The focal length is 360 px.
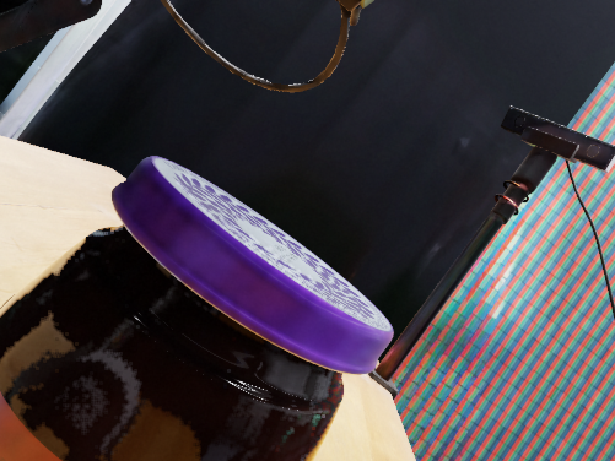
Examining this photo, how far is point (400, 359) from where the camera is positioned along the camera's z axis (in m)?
0.531

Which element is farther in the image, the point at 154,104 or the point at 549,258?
the point at 549,258

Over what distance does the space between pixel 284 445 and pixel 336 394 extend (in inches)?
0.69

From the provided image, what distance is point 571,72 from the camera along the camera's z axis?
2.638 feet

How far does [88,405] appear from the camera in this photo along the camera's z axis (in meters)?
0.053

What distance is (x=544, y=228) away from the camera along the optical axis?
89.5 cm

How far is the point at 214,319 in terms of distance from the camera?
58 mm

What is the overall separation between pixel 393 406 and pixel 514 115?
0.496m

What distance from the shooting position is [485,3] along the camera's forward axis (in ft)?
2.459

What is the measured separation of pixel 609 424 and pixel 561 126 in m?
0.930

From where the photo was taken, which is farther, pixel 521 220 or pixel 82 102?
pixel 521 220

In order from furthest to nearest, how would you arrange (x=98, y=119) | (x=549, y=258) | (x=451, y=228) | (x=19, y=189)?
1. (x=549, y=258)
2. (x=451, y=228)
3. (x=98, y=119)
4. (x=19, y=189)

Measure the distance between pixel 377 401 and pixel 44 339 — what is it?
18.35 inches

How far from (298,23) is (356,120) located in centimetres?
22.7

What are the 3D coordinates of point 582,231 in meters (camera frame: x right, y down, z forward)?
(0.770, 0.001, 0.887)

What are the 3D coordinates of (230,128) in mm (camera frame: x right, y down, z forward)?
(-143, -201, 744)

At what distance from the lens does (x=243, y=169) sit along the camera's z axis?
2.470 feet

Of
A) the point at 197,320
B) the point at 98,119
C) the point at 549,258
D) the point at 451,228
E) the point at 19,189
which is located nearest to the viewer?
the point at 197,320

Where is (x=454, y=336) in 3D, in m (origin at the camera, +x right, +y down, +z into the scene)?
(0.403, 0.287, 0.905)

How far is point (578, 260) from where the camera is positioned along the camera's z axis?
2.911 ft

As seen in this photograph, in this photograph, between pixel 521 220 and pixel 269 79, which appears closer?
pixel 269 79

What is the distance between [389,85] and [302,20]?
22.1 cm

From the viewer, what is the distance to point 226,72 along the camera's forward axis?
75.2 cm
